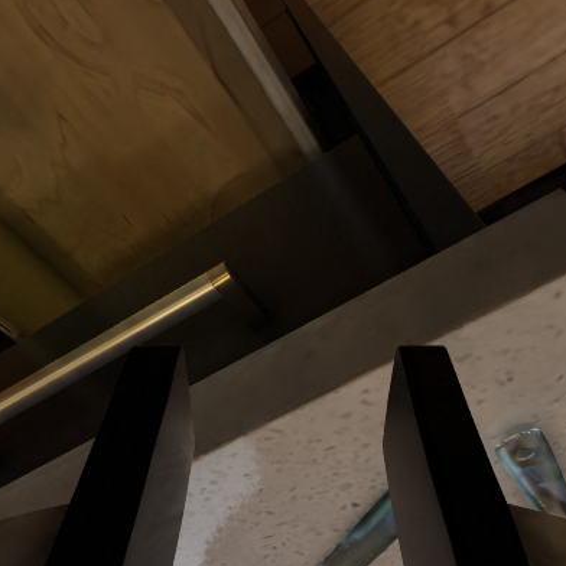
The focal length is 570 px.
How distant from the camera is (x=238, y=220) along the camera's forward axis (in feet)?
1.092

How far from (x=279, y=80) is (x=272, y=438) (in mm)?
228

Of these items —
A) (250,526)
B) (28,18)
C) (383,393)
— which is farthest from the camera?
(28,18)

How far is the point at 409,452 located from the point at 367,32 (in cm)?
103.0

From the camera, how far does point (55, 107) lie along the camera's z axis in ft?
1.362

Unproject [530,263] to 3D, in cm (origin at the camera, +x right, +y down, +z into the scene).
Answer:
(7.2, -0.6, 16.5)

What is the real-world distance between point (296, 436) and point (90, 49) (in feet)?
1.081

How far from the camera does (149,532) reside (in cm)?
6.2

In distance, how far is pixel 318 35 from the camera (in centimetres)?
50.1

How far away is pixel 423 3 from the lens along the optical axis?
0.969m

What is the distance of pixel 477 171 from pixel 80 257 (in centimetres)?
90.5

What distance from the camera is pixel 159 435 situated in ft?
0.214

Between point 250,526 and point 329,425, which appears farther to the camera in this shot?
point 250,526

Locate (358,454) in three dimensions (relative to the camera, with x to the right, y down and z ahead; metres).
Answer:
(0.026, 0.058, 0.191)

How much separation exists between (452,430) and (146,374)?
3.8 centimetres

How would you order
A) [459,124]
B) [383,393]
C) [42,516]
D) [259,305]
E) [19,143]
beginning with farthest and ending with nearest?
[459,124]
[19,143]
[259,305]
[383,393]
[42,516]

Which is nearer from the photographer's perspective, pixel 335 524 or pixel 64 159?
pixel 335 524

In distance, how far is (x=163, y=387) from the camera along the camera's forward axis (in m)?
0.070

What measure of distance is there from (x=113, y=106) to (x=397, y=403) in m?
0.397

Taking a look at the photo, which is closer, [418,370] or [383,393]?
[418,370]

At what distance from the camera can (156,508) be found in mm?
65

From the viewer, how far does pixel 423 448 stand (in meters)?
0.063

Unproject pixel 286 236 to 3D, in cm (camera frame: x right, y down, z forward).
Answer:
(0.2, -2.4, 29.0)
